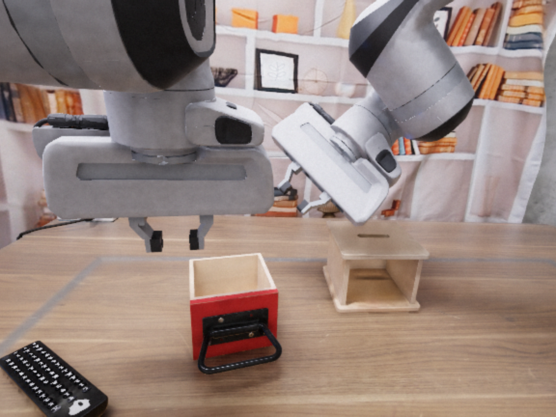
Depth to the black remote control near (36, 382), please. Reply in plain English. The black remote control near (36, 382) has a depth from the camera of 15.4in.
Depth to point (210, 51), please. Reply in plain English. Point (210, 51) has a depth from the camera of 8.5in.
Depth to the red-fronted drawer near (227, 307), please. Reply in plain English. The red-fronted drawer near (227, 307) has a depth from the camera of 17.0in.
Depth to point (126, 19), please. Reply in plain English. Point (126, 19) has a depth from the camera of 6.0in.
Depth to the wooden box near (372, 274), please. Reply in plain English. The wooden box near (372, 274) has a depth from the camera of 25.5in.
Depth to point (485, 98), please. Reply in plain English. Point (485, 98) has a depth from the camera of 35.9in.
Can you tell how far point (499, 103) is from the camera? Reply in plain English. The depth of point (499, 103) is 36.4in.
